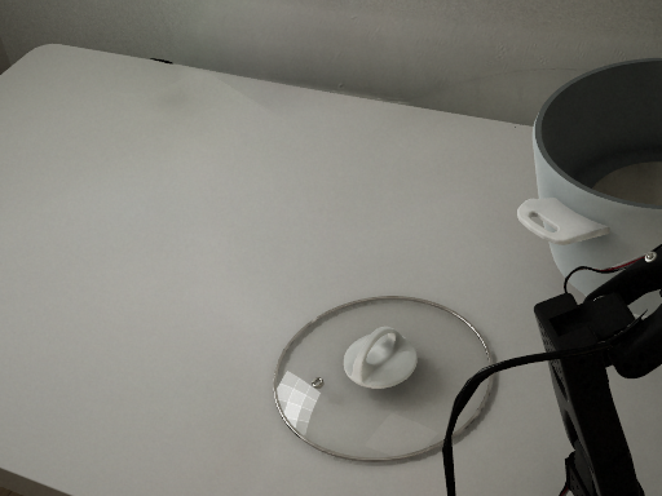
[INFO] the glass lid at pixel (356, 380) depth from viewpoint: 940mm
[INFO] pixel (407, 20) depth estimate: 1206mm
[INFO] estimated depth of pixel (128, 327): 1060mm
